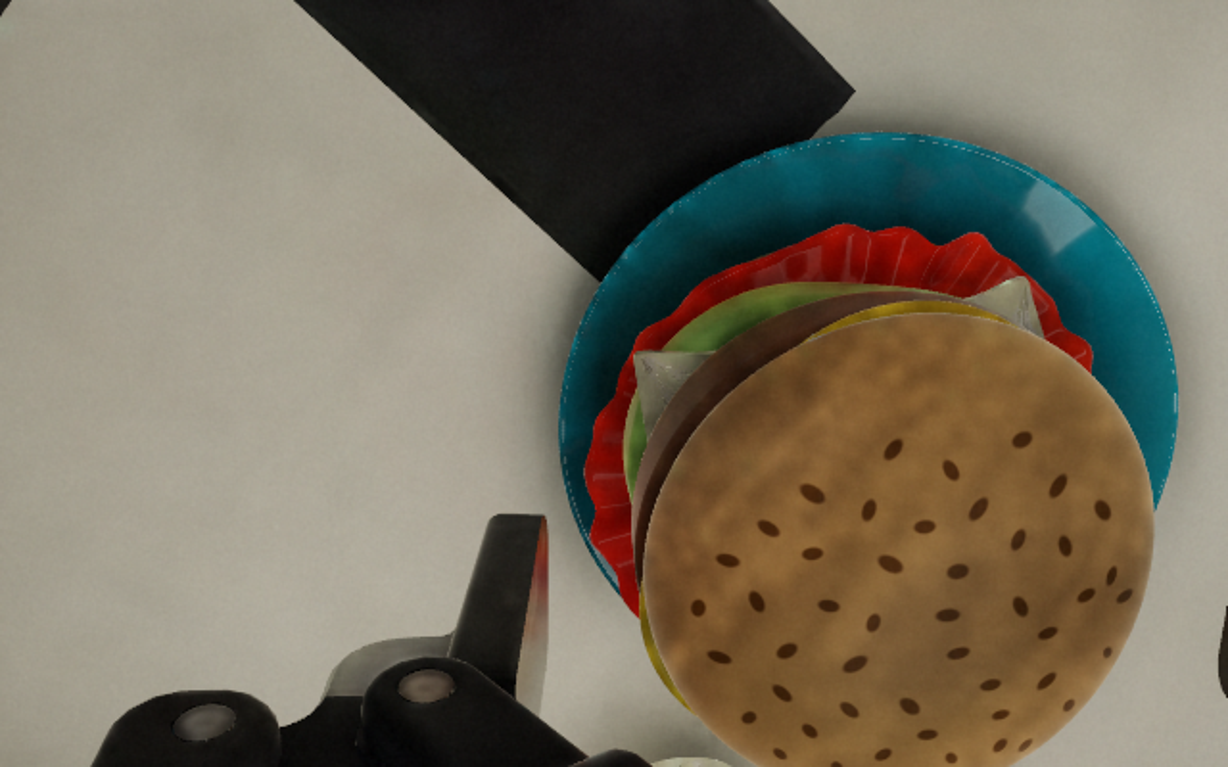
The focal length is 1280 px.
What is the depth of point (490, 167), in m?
0.204
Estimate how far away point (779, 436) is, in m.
0.151
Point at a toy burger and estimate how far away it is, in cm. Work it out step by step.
Position in the image: (779, 511)
Edge pixels: (641, 631), (1110, 396)
Size in pixels = √((1110 − 641)² + (631 − 396)²) = 525 px
True size ≈ 6.5 cm
Distance = focal length × true size / size in pixels = 1280 × 6.5 / 525 = 15.8 cm
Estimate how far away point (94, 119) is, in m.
0.204
